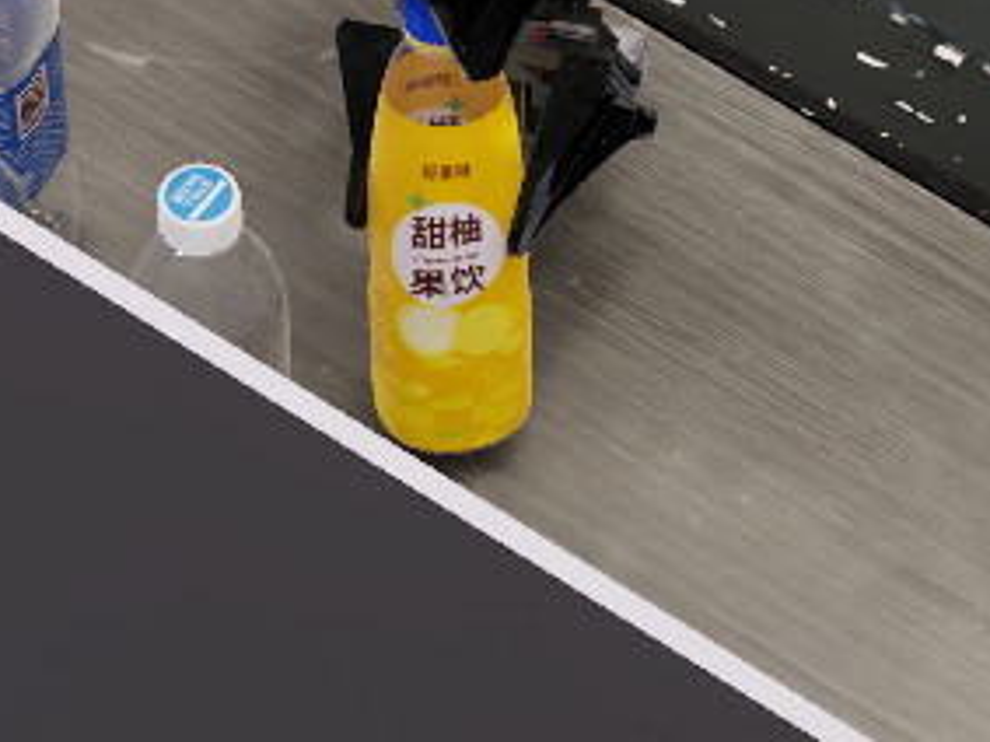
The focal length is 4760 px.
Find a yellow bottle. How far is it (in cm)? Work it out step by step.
Location: (432, 369)
Endpoints: (370, 241), (507, 241)
Span in pixels = 507 − 370 = 137 px
Physical span ≈ 5.4 cm
Depth = focal length × physical span ÷ span in pixels = 4760 × 5.4 ÷ 137 = 187.6 cm
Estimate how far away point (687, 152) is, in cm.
201.6
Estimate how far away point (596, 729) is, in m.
0.82
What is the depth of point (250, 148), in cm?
200.7
